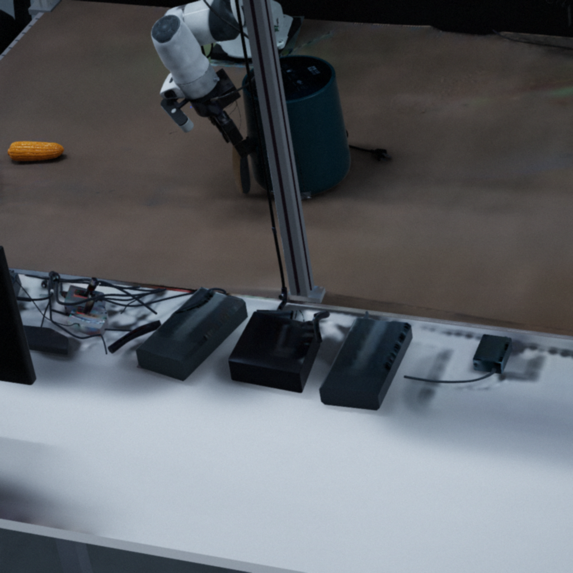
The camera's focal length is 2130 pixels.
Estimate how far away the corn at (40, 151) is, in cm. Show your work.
Physical size: about 13.5 cm
Endpoints: (7, 151), (63, 151)
Apparent size = 63 - 7 = 56 px
Distance = focal length * physical size / apparent size = 2130 * 13.5 / 56 = 513.5 cm
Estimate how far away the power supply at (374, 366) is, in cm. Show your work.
Physical size: about 12.8 cm
Endpoints: (338, 350), (394, 376)
Apparent size = sqrt((394 - 338)^2 + (376 - 350)^2) = 62 px
Distance = focal length * physical size / apparent size = 2130 * 12.8 / 62 = 439.7 cm
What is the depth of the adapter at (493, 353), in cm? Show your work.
Physical size: about 7.0 cm
Endpoints: (475, 351), (509, 356)
Apparent size = sqrt((509 - 475)^2 + (356 - 351)^2) = 34 px
Distance = focal length * physical size / apparent size = 2130 * 7.0 / 34 = 438.5 cm
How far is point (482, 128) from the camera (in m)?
4.973
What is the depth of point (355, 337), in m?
4.309
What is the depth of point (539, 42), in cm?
526.3
